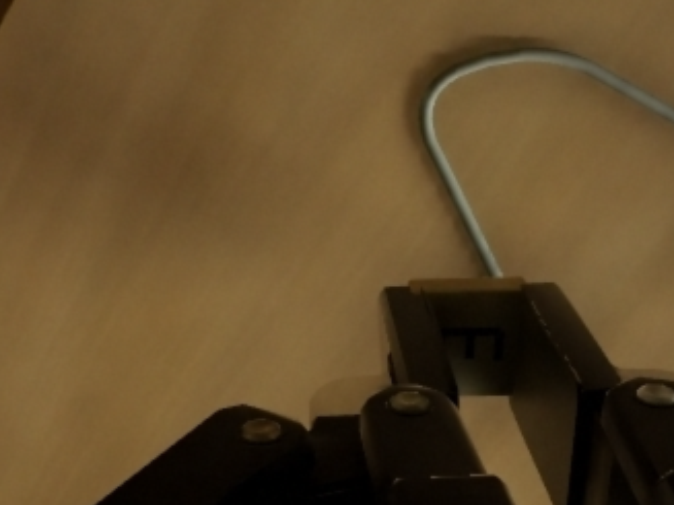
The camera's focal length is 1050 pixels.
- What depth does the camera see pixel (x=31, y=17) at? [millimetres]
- 175mm
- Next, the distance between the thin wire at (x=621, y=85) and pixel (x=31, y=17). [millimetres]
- 100mm
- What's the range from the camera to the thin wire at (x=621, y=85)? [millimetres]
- 183mm
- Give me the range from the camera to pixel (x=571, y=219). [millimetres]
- 195mm
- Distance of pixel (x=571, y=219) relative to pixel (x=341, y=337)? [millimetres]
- 48mm
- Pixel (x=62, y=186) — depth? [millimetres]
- 186mm
